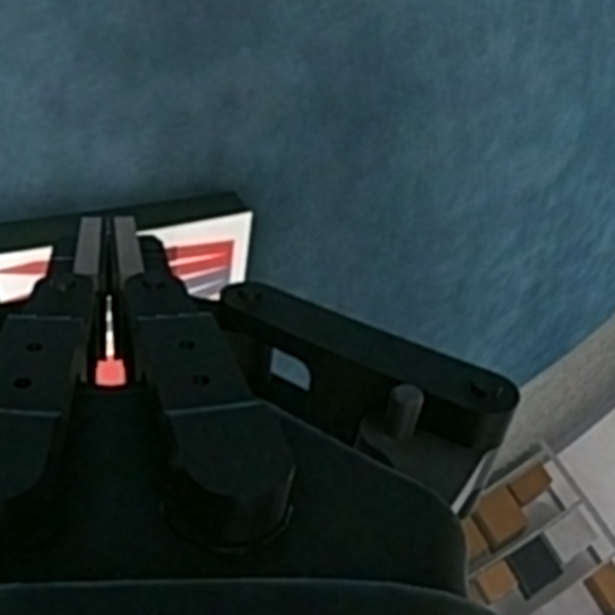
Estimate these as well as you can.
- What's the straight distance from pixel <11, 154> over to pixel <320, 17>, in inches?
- 4.3 inches
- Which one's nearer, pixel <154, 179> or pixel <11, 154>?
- pixel <11, 154>
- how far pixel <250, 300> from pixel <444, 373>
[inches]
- 1.5 inches
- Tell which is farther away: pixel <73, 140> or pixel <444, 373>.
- pixel <73, 140>
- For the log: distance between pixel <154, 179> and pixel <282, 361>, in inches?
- 5.2 inches
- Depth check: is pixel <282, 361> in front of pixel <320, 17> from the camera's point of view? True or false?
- false
